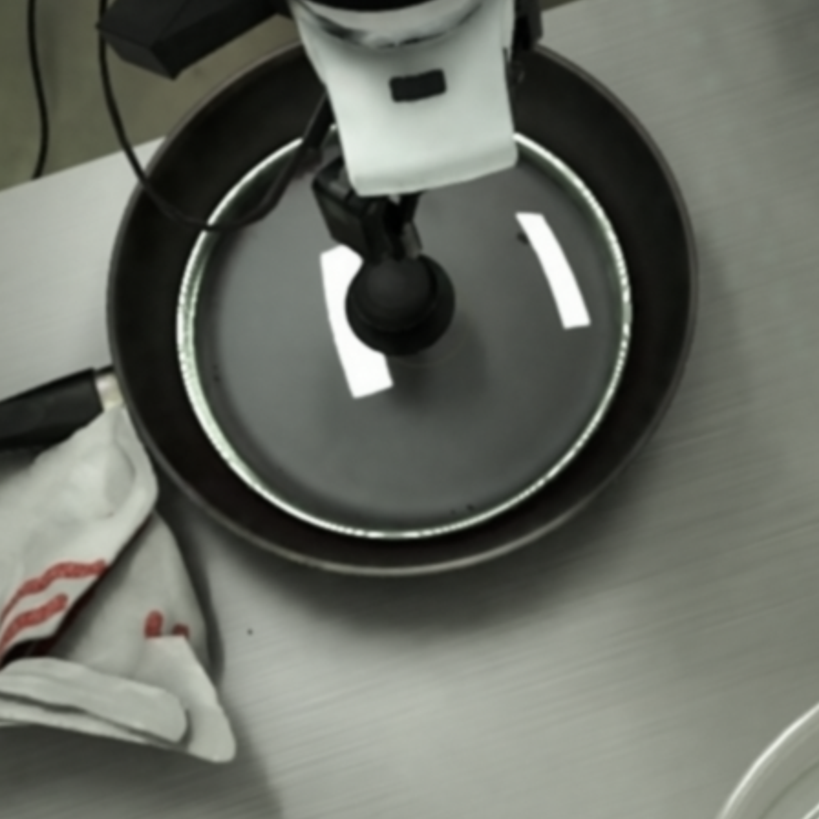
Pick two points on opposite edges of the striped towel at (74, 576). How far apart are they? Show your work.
Physical size ≈ 15.8 cm
Opposite edges: (63, 727), (86, 426)
Apparent size = √((86 - 63)² + (727 - 426)²) = 302 px
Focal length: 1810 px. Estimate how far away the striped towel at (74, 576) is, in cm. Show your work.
Distance from the camera = focal length × physical size / apparent size = 1810 × 15.8 / 302 = 94.7 cm
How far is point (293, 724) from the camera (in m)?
0.950
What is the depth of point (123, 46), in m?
0.721
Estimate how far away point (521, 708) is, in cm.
94.1
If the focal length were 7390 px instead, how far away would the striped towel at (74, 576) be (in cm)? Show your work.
Distance from the camera = focal length × physical size / apparent size = 7390 × 15.8 / 302 = 386.6 cm
